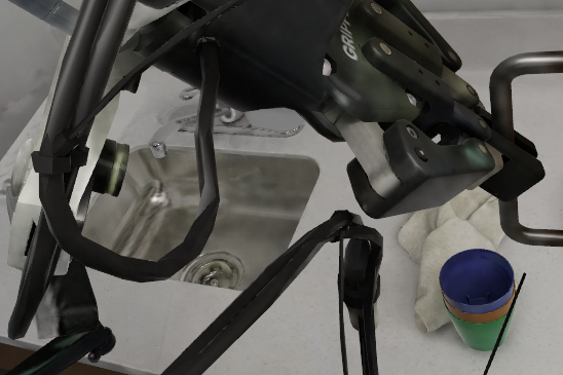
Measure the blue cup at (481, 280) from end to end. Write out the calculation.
Actual size ≈ 7.7 cm
Edge pixels: (439, 280), (513, 280)
Size in pixels = 513 - 439 = 74 px
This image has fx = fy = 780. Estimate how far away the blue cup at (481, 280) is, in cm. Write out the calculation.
Distance = focal length · actual size / size in pixels = 780 · 7.7 / 74 = 81.2 cm
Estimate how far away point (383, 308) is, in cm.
98.9
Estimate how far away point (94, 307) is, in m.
0.59
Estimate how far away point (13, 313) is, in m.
0.19
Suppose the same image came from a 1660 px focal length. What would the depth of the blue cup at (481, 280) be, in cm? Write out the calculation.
Distance = focal length · actual size / size in pixels = 1660 · 7.7 / 74 = 172.7 cm
